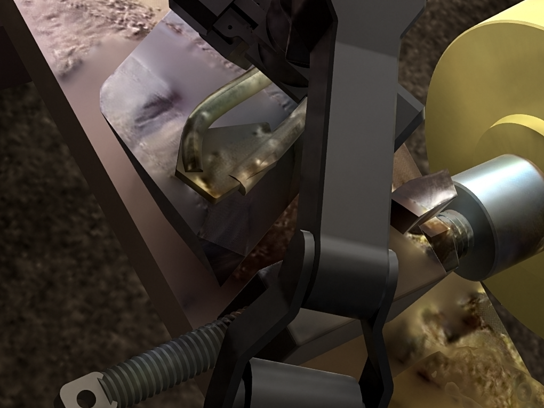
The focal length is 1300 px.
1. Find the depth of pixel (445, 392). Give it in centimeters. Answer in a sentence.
I'd say 111.7 cm.
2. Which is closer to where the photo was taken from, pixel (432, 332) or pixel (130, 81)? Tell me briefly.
Pixel (130, 81).
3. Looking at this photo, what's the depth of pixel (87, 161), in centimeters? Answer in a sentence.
It's roughly 112.5 cm from the lens.
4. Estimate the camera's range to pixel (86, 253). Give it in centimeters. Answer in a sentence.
Pixel (86, 253) sits about 143.8 cm away.
